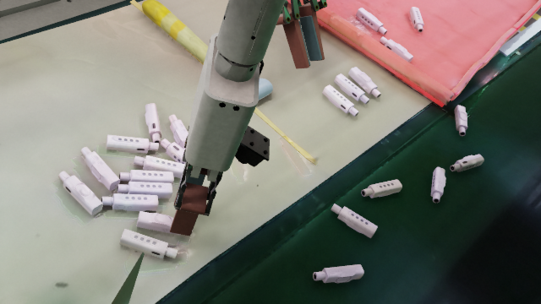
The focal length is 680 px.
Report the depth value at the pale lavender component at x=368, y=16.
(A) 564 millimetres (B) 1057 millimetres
B
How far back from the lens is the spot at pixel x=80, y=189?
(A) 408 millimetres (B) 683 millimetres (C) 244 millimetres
B
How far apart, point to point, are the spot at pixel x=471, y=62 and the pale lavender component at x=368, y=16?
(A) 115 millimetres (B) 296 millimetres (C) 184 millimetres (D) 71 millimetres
C
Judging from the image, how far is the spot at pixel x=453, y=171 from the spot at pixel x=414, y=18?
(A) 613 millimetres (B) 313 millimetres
B
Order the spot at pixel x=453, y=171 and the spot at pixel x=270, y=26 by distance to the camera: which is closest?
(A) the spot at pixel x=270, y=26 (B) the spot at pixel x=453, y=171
A
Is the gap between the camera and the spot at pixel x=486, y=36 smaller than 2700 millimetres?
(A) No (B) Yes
B
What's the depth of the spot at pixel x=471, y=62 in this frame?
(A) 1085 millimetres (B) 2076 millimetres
A
